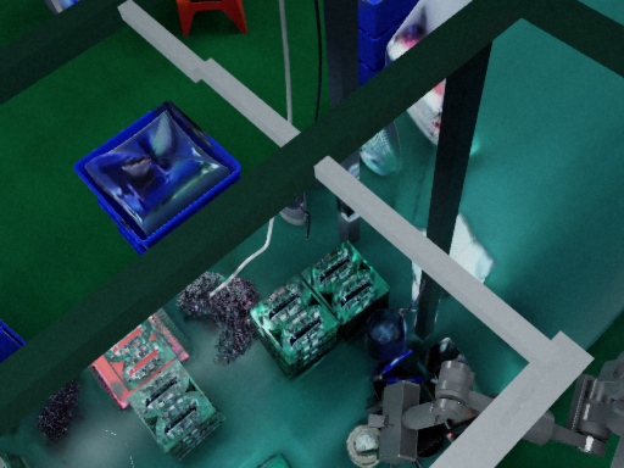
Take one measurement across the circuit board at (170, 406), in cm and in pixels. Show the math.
True size ≈ 17.0 cm
Edge pixels: (150, 379), (190, 432)
Apparent size = √((190 - 150)² + (432 - 379)²) = 66 px
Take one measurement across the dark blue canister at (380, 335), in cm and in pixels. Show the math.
True size ≈ 10.0 cm
Edge pixels: (365, 335), (405, 337)
Apparent size = √((405 - 365)² + (337 - 335)²) = 40 px
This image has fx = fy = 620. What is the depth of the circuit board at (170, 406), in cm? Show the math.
Depth = focal length · true size / apparent size = 620 · 17.0 / 66 = 159.7 cm
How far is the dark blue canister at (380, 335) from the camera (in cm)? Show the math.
Depth = focal length · true size / apparent size = 620 · 10.0 / 40 = 155.0 cm
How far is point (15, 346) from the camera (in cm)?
234.2
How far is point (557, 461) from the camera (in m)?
2.236
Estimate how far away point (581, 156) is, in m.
1.935
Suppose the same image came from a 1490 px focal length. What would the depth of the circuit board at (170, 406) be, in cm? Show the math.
Depth = focal length · true size / apparent size = 1490 · 17.0 / 66 = 383.8 cm
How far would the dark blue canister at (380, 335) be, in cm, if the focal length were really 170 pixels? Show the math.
Depth = focal length · true size / apparent size = 170 · 10.0 / 40 = 42.5 cm
